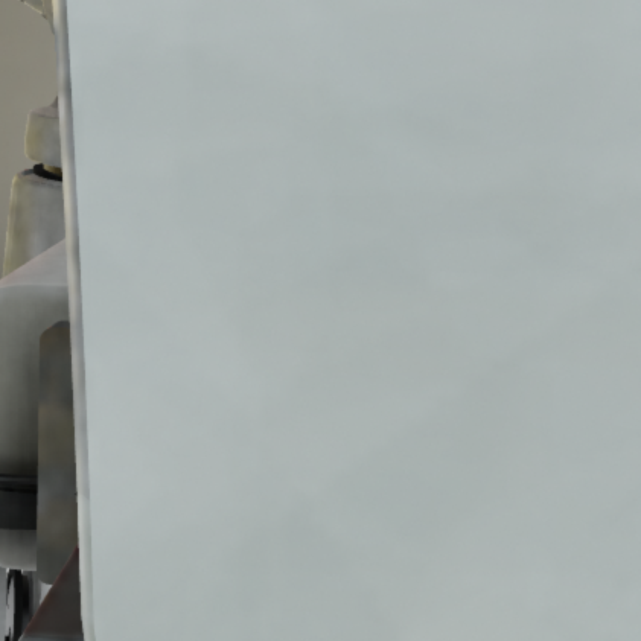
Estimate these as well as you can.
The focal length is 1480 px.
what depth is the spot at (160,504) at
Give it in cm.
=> Approx. 10.6 cm.
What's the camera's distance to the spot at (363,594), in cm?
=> Approx. 10.8 cm.
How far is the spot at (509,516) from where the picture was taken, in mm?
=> Approx. 104 mm.
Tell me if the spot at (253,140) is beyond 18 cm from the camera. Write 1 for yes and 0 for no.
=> 0
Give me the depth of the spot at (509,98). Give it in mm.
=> Approx. 91 mm.
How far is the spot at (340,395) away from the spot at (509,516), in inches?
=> Approx. 0.6 in.
